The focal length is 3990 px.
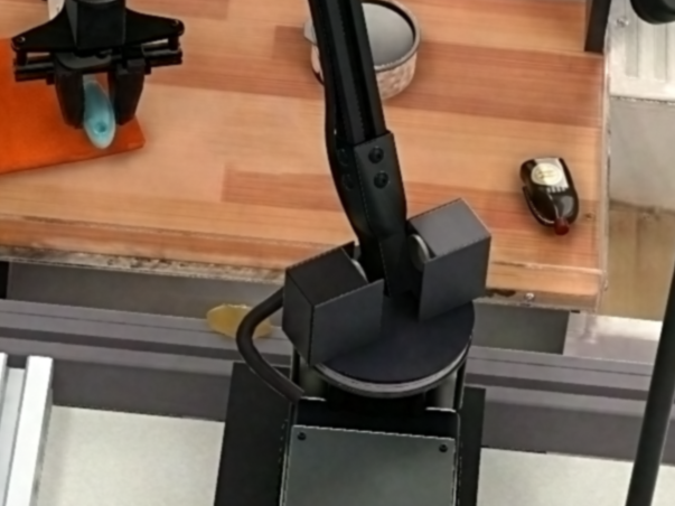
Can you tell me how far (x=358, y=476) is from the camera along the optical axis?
6.765 feet

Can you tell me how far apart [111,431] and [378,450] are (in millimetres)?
213

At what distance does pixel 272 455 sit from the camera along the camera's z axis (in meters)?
2.16

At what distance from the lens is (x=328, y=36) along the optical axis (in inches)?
78.90

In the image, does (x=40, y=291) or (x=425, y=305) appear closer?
(x=425, y=305)

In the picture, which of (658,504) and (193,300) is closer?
(658,504)

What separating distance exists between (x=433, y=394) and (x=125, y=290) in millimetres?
343

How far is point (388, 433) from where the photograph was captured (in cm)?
208.2

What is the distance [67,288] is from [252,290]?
0.364 feet

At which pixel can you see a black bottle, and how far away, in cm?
[547,200], 235.9 cm

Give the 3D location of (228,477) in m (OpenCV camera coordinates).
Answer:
(-0.058, 0.121, 2.145)

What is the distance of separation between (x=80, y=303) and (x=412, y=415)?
36.5 centimetres

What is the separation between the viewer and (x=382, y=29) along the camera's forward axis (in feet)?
7.99

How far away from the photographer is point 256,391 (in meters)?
2.19

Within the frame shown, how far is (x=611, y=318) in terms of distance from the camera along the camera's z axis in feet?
7.97

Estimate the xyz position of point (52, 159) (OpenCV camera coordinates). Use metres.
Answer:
(-0.169, -0.055, 2.368)

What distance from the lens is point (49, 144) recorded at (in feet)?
7.79
